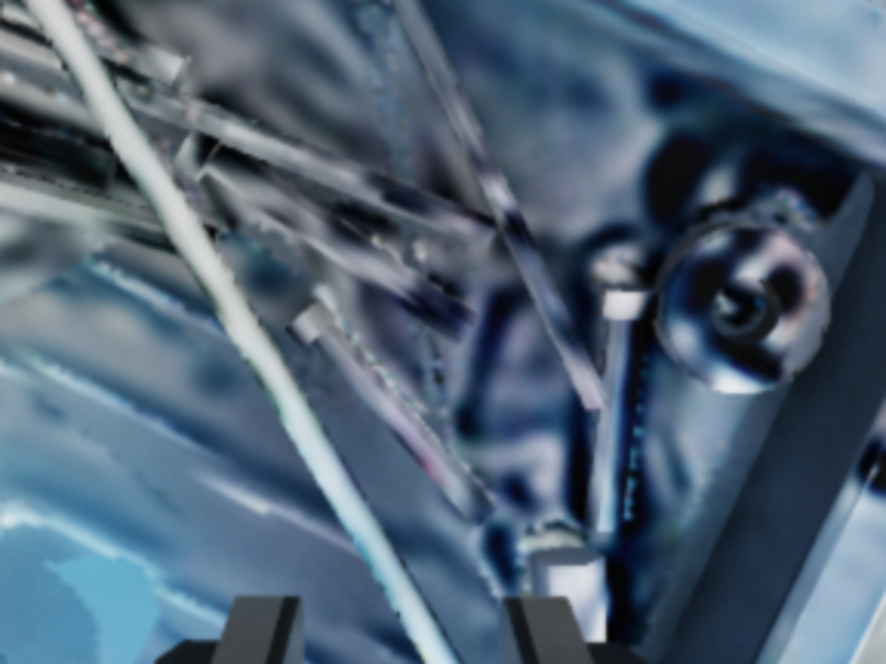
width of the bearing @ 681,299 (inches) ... 1
